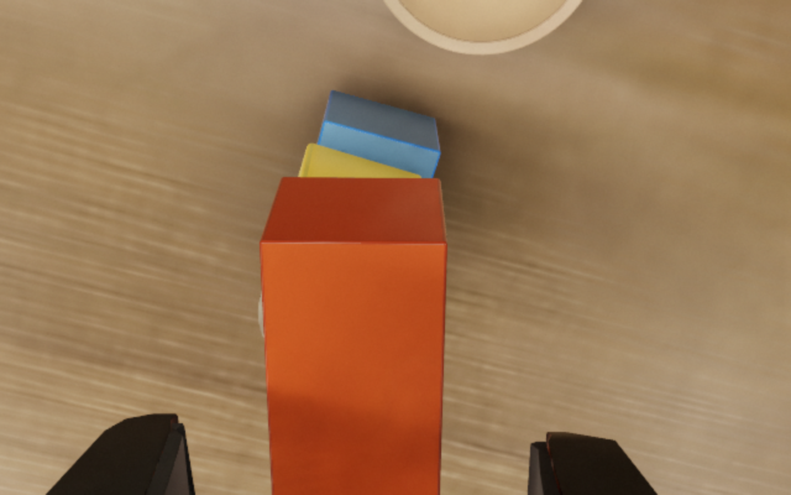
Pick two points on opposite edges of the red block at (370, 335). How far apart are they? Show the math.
Actual size ≈ 2.9 cm
Edge pixels: (264, 335), (444, 335)
Size in the image = 444 - 264 = 180 px
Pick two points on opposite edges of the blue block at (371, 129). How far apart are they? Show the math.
Actual size ≈ 3.0 cm
Edge pixels: (324, 114), (439, 151)
Size in the image = √((439 - 324)² + (151 - 114)²) = 121 px
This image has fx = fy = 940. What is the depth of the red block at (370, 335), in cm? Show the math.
Depth = focal length × actual size / size in the image = 940 × 2.9 / 180 = 15.1 cm
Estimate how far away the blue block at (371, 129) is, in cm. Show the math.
Depth = focal length × actual size / size in the image = 940 × 3.0 / 121 = 23.3 cm
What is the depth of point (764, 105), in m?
0.258
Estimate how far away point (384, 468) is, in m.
0.161
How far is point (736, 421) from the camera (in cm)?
29.9
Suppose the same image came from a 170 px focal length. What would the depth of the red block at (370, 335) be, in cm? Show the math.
Depth = focal length × actual size / size in the image = 170 × 2.9 / 180 = 2.7 cm
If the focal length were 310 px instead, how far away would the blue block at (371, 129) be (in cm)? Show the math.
Depth = focal length × actual size / size in the image = 310 × 3.0 / 121 = 7.7 cm
